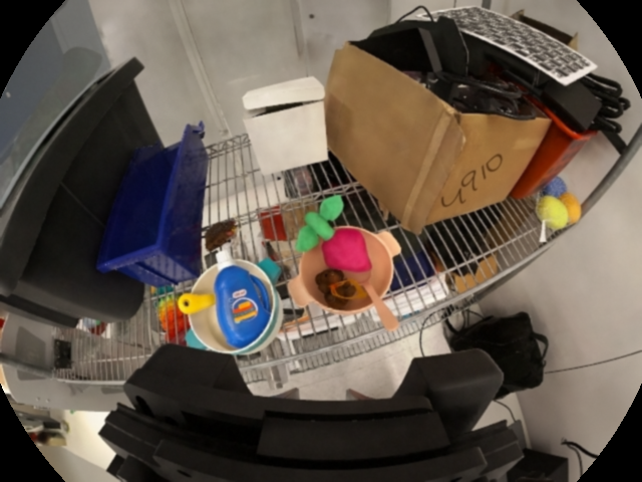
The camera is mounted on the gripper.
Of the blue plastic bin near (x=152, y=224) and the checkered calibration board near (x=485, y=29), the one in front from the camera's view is the checkered calibration board.
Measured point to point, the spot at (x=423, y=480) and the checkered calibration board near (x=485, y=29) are forty-nine centimetres apart.
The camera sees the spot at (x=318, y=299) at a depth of thirty-two centimetres.
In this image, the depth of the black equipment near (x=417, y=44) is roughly twenty-one centimetres.
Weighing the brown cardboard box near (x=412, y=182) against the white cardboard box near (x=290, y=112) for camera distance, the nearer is the brown cardboard box.
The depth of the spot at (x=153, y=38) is fifty-five centimetres.
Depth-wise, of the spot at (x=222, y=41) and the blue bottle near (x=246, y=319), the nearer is the blue bottle near (x=246, y=319).
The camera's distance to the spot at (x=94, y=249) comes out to twenty-four centimetres.
